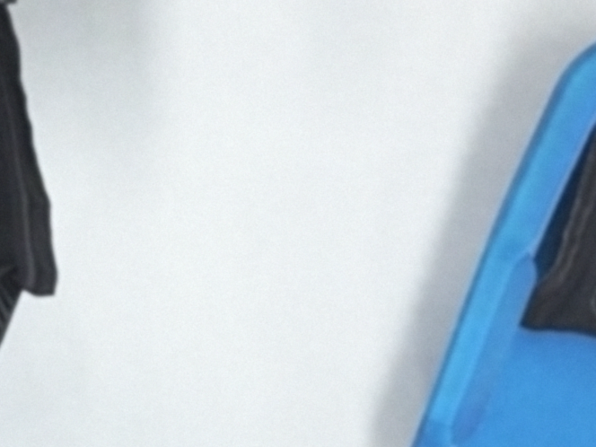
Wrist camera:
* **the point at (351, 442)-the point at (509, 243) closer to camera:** point at (509, 243)
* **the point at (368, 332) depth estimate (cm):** 32.5
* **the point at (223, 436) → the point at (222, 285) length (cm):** 8.5
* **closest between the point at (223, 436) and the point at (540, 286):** point at (540, 286)
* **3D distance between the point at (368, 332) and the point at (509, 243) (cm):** 11.4
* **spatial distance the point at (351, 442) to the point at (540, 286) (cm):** 12.5
